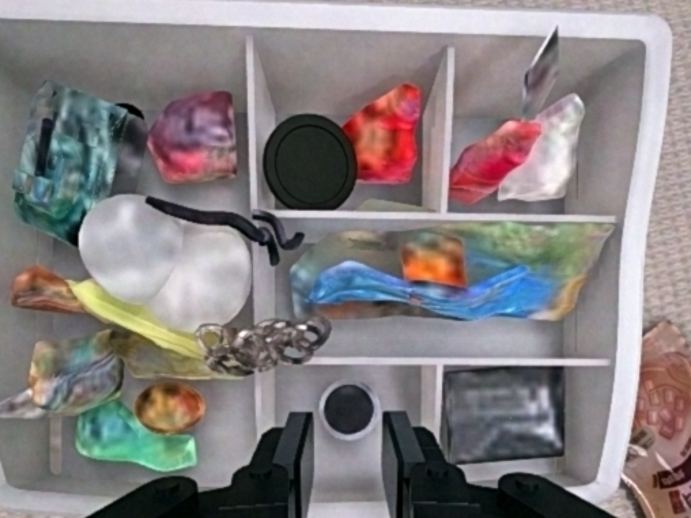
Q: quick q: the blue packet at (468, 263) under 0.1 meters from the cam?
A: no
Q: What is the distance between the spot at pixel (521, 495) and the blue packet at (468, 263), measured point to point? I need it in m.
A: 0.092 meters
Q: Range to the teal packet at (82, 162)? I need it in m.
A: 0.173 meters
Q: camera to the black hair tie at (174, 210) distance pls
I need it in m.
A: 0.152 meters
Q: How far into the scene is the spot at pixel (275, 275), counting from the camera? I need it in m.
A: 0.203 meters
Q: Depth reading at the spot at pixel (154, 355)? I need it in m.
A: 0.184 meters
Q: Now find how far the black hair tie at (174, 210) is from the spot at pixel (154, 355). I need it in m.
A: 0.060 meters
